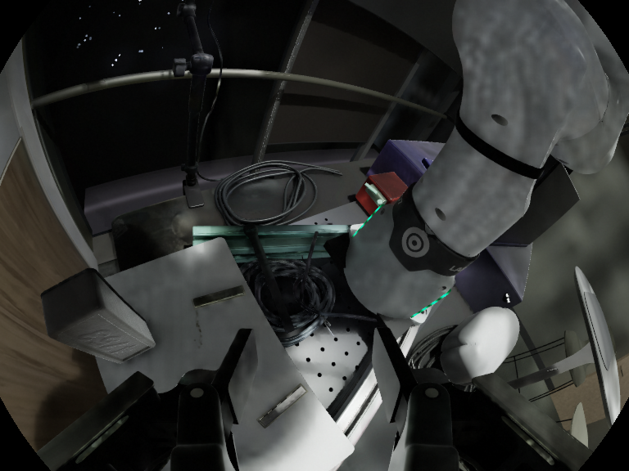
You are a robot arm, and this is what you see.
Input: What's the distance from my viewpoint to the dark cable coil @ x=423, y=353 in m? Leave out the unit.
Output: 0.350
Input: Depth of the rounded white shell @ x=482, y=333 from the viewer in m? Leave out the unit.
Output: 0.303
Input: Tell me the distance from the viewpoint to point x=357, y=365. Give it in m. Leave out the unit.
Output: 0.303
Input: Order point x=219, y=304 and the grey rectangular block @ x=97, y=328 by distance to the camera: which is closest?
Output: grey rectangular block @ x=97, y=328
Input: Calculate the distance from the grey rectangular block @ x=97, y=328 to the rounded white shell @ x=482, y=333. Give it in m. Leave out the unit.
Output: 0.466
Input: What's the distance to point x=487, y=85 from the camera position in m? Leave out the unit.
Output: 0.114
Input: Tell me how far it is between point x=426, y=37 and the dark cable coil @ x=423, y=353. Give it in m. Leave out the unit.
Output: 1.583
